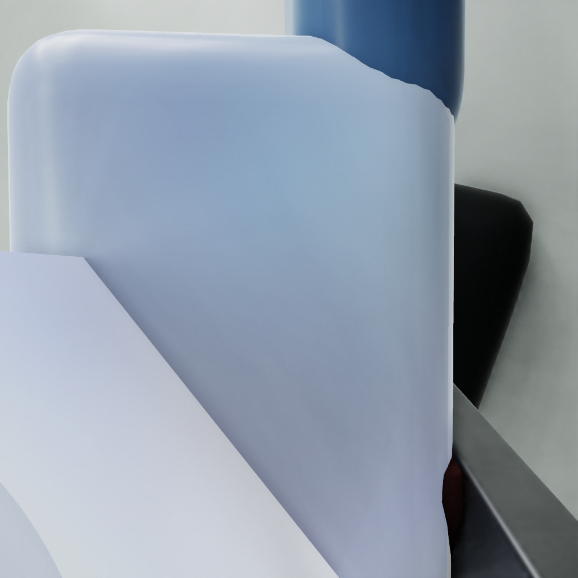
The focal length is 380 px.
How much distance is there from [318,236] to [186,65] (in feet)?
0.060

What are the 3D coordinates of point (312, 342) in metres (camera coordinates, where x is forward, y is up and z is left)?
(0.033, -0.005, -0.002)

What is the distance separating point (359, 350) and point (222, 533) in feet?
0.056

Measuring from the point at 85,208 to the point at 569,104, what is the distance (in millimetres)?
195

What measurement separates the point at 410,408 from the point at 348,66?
1.20 inches

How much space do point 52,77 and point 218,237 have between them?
0.063 ft

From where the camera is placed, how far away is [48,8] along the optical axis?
0.888 ft

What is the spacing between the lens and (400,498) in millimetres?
34

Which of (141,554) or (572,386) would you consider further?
(572,386)

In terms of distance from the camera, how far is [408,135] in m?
0.033

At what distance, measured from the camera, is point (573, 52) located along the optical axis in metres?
0.157

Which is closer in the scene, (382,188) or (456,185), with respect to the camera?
(382,188)

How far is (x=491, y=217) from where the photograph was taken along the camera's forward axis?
134mm

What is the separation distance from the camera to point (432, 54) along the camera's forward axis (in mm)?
33

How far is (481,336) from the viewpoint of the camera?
13.0cm

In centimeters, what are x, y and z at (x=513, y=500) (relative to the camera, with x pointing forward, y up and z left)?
(3.2, -1.8, -1.9)

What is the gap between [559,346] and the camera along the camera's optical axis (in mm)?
149

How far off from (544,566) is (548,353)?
0.150 meters

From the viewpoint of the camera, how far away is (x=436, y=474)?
35 mm

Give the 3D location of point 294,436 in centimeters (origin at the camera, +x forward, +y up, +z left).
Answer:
(3.3, -1.3, 0.0)
